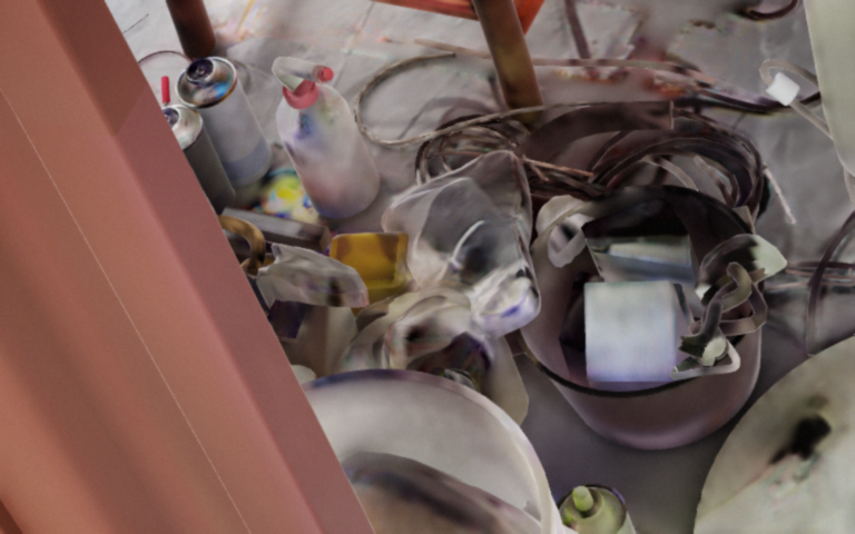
the white spray bottle located at (302, 115), width
=> approximately 0.07 m
distance the white spray bottle located at (302, 115) and the translucent plastic bag located at (489, 239)
=> approximately 0.25 m
